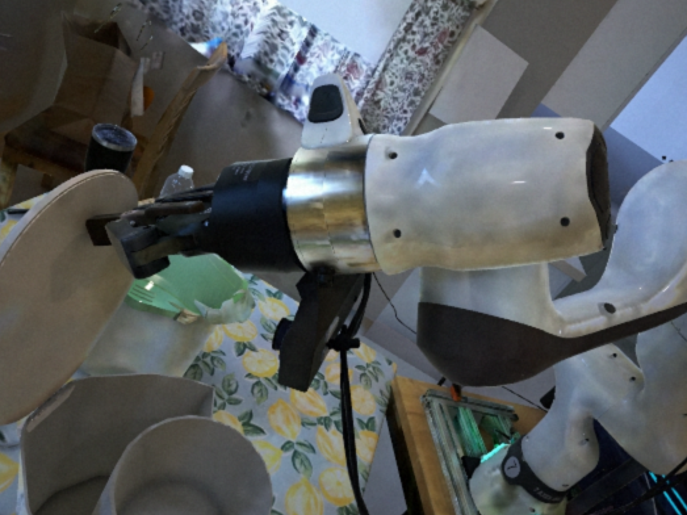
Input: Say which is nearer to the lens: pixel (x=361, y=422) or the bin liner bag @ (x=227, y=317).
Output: The bin liner bag @ (x=227, y=317).
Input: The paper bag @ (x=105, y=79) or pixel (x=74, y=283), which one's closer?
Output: Pixel (x=74, y=283).
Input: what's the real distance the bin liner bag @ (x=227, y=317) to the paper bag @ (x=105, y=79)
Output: About 136.7cm.
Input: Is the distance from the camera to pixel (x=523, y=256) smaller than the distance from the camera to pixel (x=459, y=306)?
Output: Yes.
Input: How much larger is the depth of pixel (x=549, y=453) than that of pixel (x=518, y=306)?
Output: About 50.1cm.
